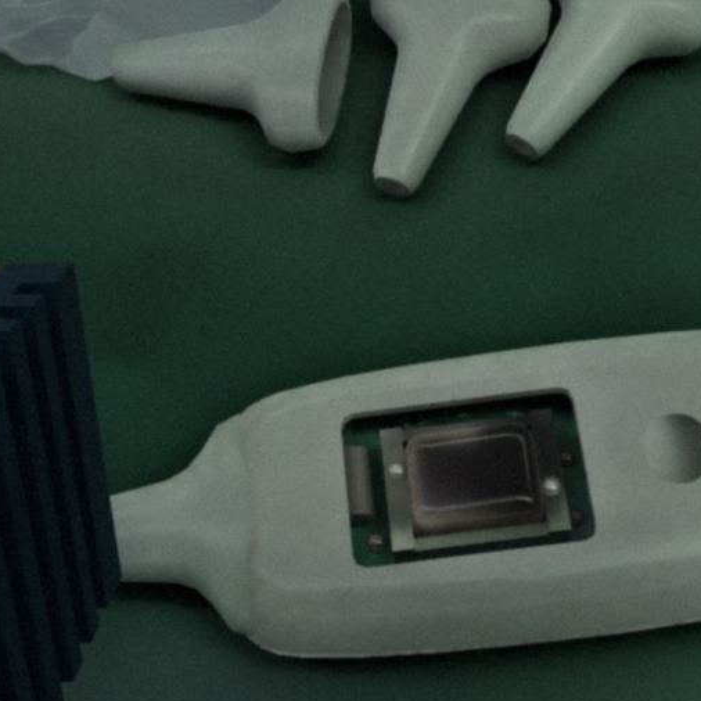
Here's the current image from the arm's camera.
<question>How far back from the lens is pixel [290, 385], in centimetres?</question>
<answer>around 15.1 centimetres</answer>
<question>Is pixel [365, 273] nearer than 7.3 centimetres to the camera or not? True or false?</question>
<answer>false</answer>
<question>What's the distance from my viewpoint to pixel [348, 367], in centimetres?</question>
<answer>around 15.1 centimetres</answer>
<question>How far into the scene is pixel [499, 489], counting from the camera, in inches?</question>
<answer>around 4.8 inches</answer>
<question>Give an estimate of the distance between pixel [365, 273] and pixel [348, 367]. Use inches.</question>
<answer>around 0.6 inches</answer>
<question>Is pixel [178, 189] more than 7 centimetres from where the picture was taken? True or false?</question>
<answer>true</answer>
